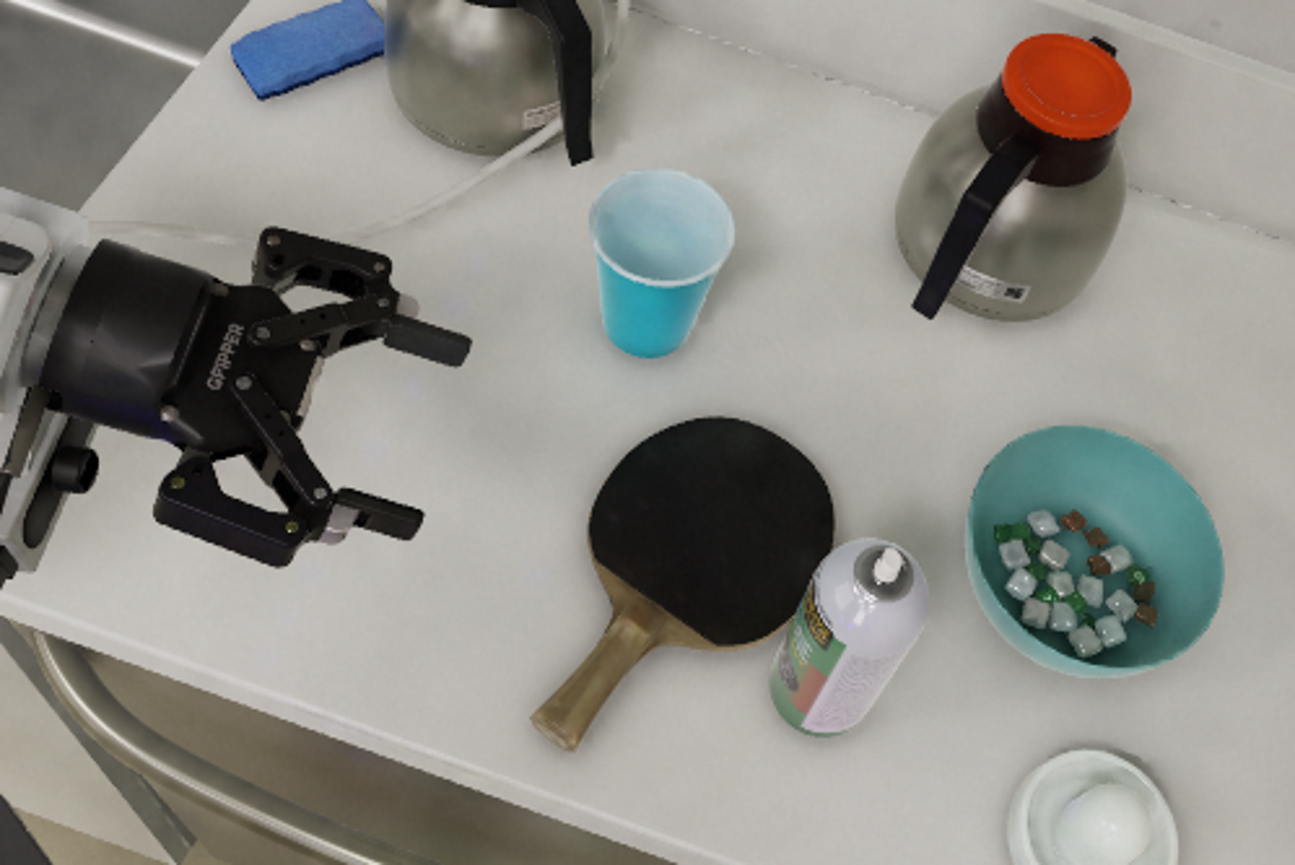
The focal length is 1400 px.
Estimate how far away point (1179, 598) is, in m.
0.925
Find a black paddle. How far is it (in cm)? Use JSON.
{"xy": [670, 557], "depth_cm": 88.5}
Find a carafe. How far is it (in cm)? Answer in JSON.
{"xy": [1060, 211], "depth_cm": 97.5}
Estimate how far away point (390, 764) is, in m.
0.883
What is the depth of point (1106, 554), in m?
0.947
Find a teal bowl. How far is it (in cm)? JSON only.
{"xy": [1189, 590], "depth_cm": 92.0}
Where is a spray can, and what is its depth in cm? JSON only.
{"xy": [857, 593], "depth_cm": 72.4}
